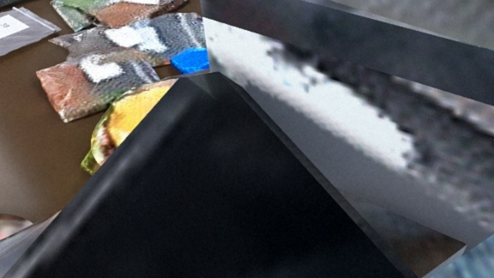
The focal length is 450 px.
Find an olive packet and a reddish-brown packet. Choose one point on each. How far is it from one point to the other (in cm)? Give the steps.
Olive packet: pixel (69, 7), depth ≈ 33.7 cm
Reddish-brown packet: pixel (81, 80), depth ≈ 27.1 cm
Offset across the image ≈ 7.8 cm
Depth offset = 33.7 − 27.1 = 6.6 cm
Total distance = √(offset across the image² + depth offset²) = √(7.8² + 6.6²) = 10.2 cm
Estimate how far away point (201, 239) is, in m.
0.111
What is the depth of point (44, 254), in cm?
13.4
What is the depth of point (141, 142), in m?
0.131
